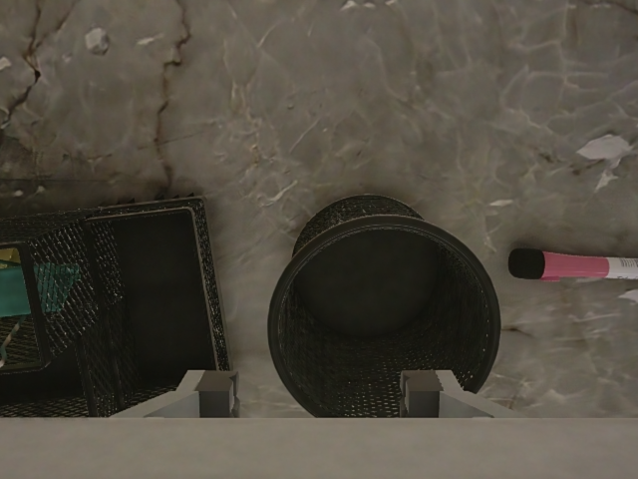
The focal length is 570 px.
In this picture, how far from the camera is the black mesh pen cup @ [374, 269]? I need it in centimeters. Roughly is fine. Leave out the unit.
31
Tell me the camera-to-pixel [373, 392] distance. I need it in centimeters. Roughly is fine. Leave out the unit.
25
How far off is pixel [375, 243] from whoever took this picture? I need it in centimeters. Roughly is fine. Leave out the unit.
31
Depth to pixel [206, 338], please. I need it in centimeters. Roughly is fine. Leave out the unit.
32
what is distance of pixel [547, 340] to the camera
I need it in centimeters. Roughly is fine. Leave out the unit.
32
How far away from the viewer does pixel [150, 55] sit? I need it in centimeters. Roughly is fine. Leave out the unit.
29
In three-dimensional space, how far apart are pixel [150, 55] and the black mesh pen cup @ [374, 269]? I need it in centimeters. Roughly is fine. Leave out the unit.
16
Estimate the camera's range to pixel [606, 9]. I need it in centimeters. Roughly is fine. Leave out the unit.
28
